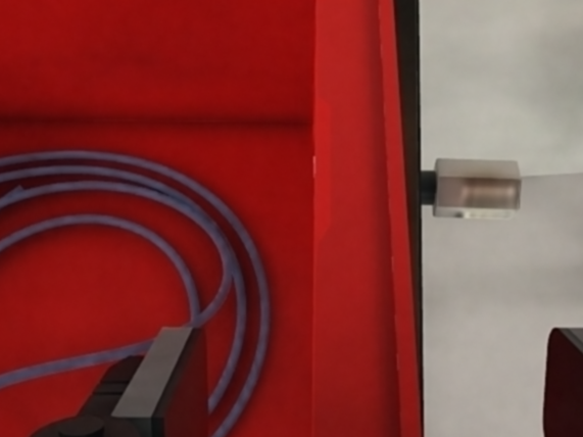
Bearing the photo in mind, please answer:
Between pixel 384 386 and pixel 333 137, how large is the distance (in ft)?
0.145

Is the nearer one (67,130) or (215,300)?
(215,300)

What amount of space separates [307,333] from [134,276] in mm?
64

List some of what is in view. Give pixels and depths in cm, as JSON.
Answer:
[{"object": "blue cables", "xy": [258, 361], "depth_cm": 24.8}]

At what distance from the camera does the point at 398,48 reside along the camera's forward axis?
0.315m

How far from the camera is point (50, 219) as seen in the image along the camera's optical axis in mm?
286

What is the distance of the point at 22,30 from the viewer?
267 mm

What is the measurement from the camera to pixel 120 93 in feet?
0.956

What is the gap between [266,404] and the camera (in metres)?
0.244

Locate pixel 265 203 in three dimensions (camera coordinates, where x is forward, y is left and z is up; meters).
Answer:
(0.281, 0.009, 0.005)

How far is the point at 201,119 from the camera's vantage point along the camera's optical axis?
0.301 meters

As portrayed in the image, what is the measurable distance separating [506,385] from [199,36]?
390 millimetres

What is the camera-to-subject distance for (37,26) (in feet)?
0.868

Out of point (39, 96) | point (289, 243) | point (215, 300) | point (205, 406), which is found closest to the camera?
point (205, 406)

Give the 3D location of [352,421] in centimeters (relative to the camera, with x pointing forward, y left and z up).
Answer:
(10.8, -0.8, -2.8)

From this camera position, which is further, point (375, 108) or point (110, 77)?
point (110, 77)

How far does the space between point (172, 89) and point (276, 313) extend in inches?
3.61

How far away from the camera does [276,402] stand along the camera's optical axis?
244 mm
